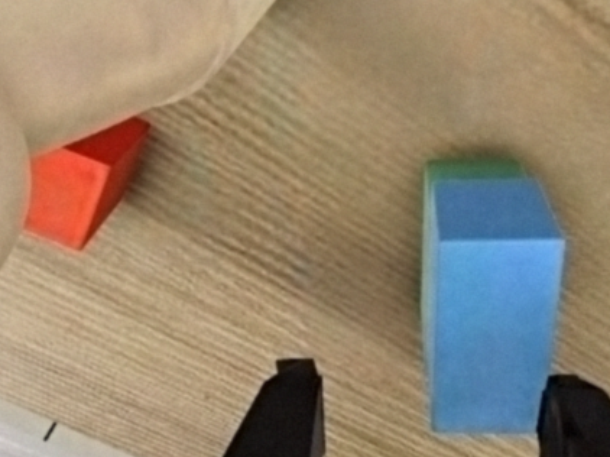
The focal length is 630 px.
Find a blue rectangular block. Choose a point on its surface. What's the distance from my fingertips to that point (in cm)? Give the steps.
Where the fingertips would meet: at (430, 400), depth ≈ 14.0 cm
Blue rectangular block: at (502, 323), depth ≈ 14.2 cm
Forward = object depth − fingertip depth = 14.2 − 14.0 = 0.2 cm
Right of the fingertips ≈ 1.7 cm
Down from the fingertips ≈ -1.7 cm
Distance = √(forward² + right² + down²) = √(0.2² + 1.7² + (-1.7)²) = 2.4 cm
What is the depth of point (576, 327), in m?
0.217
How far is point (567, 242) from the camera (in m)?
0.201
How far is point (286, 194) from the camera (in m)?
0.196
